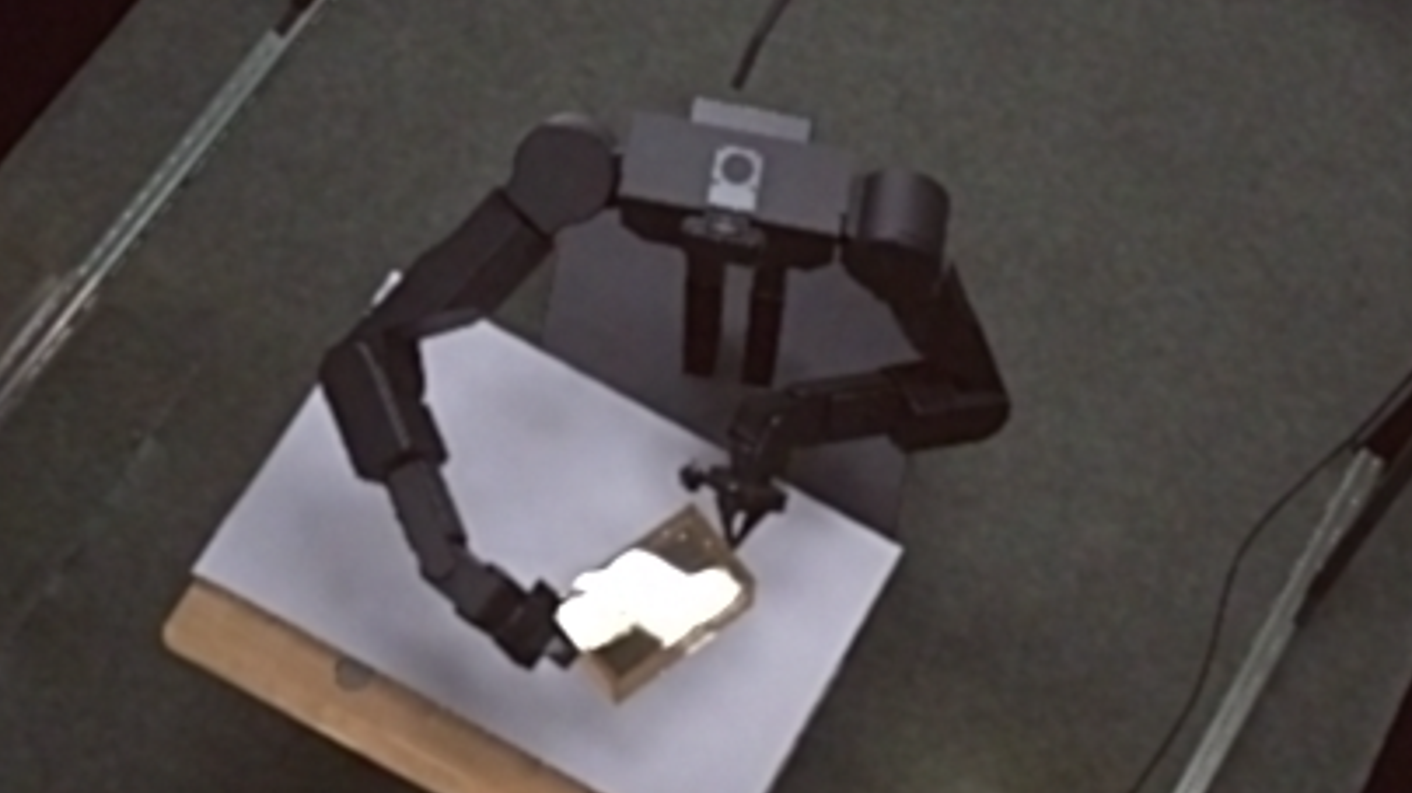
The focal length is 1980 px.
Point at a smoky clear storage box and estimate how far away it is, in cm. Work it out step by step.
Location: (686, 557)
Opposite edges: (617, 552), (690, 652)
Apparent size = sqrt((690 - 617)**2 + (652 - 552)**2) = 124 px
Actual size ~ 16.4 cm
Distance = focal length * actual size / apparent size = 1980 * 16.4 / 124 = 261.9 cm
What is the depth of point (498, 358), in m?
2.739
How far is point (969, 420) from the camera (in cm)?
265.2
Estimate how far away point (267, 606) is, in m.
2.623
